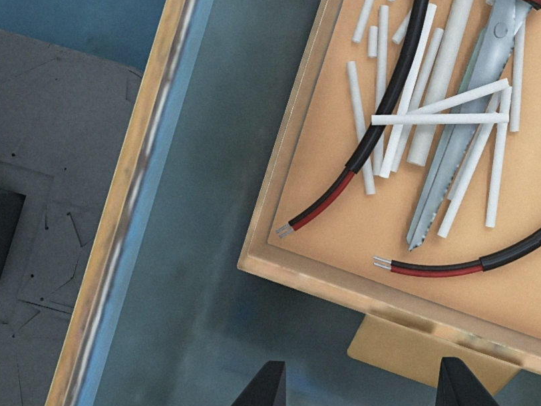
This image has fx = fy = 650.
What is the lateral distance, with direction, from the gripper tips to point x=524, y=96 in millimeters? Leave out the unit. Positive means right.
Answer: +62
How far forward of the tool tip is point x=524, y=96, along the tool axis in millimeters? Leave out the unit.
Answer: 157
